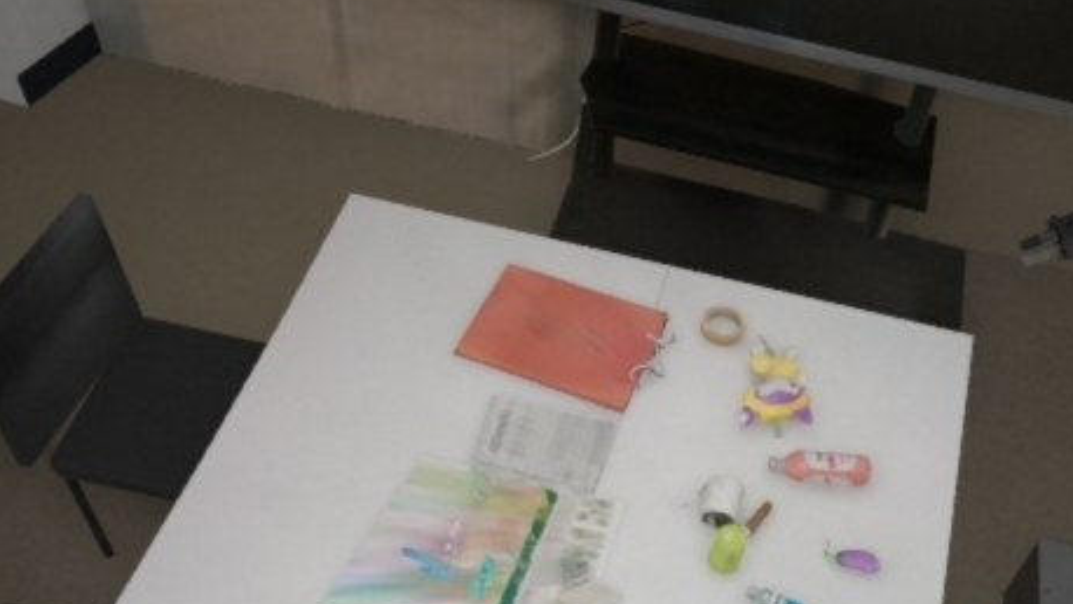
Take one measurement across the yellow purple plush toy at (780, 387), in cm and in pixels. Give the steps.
True span ≈ 19.0 cm
Edge pixels: (774, 435), (786, 347)
Span in the image = sqrt((786 - 774)^2 + (435 - 347)^2) = 89 px
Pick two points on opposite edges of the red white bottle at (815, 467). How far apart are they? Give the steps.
True span ≈ 17.6 cm
Edge pixels: (782, 465), (870, 471)
Span in the image = sqrt((870 - 782)^2 + (471 - 465)^2) = 88 px
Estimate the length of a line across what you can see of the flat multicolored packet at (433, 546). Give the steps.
True span ≈ 29.9 cm
Edge pixels: (377, 523), (521, 582)
Span in the image = sqrt((521 - 377)^2 + (582 - 523)^2) = 156 px
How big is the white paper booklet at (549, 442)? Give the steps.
True span ≈ 25.0 cm
Edge pixels: (482, 426), (602, 456)
Span in the image = sqrt((602 - 482)^2 + (456 - 426)^2) = 124 px
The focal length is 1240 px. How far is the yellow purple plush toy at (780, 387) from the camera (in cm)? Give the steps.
Distance = focal length * true span / span in the image = 1240 * 19.0 / 89 = 264.7 cm
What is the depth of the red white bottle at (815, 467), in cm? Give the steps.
Distance = focal length * true span / span in the image = 1240 * 17.6 / 88 = 248.0 cm
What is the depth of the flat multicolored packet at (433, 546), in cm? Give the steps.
Distance = focal length * true span / span in the image = 1240 * 29.9 / 156 = 237.7 cm
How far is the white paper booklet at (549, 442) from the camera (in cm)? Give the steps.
Distance = focal length * true span / span in the image = 1240 * 25.0 / 124 = 250.0 cm
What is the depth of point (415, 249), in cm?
277.0
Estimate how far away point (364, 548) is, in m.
2.306
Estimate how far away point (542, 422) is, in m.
2.521
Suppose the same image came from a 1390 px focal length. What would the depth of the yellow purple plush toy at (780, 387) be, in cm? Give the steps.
Distance = focal length * true span / span in the image = 1390 * 19.0 / 89 = 296.7 cm
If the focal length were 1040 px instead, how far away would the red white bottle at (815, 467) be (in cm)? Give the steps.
Distance = focal length * true span / span in the image = 1040 * 17.6 / 88 = 208.0 cm
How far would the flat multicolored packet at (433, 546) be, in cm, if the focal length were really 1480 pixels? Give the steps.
Distance = focal length * true span / span in the image = 1480 * 29.9 / 156 = 283.7 cm
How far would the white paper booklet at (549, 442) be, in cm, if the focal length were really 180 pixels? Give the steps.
Distance = focal length * true span / span in the image = 180 * 25.0 / 124 = 36.3 cm
